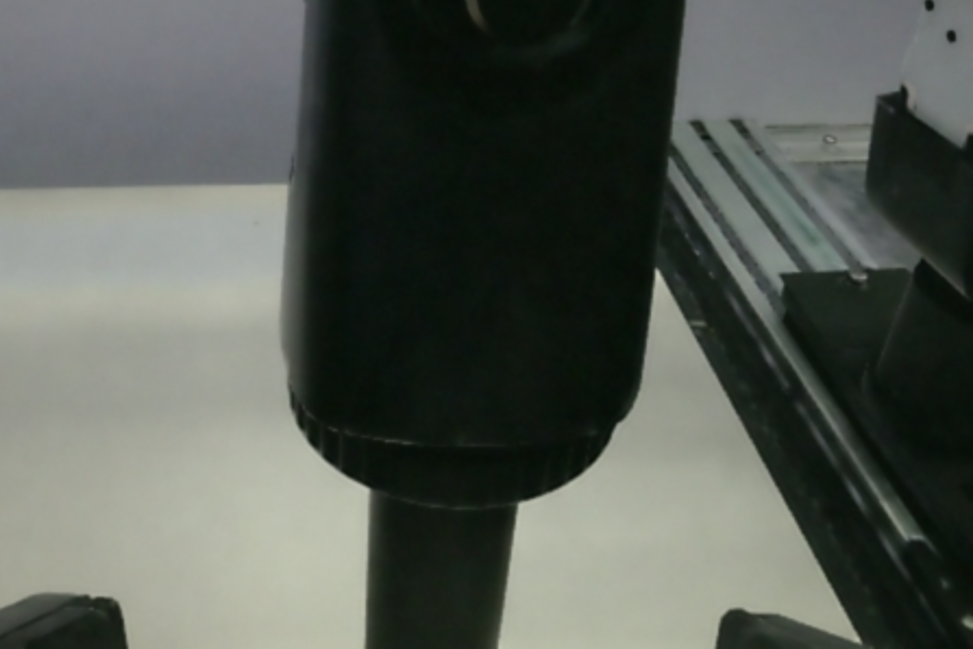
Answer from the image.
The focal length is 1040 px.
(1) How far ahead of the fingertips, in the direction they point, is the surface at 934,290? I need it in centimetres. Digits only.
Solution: 28.6
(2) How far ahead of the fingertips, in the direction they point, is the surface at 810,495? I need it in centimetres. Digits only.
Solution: 27.0
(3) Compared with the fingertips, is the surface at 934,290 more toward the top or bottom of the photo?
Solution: top
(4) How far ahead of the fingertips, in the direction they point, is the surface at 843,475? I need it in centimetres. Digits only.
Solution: 28.1
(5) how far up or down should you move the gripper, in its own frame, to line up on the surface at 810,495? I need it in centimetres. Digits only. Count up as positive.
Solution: -26.9
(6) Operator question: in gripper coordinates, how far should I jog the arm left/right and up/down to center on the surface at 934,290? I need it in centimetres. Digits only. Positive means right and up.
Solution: (21.4, -16.8)
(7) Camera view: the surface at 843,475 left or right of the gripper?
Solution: right
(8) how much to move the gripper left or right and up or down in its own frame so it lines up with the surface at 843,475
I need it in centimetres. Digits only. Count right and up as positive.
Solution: (19.6, -26.7)
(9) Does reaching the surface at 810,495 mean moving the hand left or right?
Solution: right
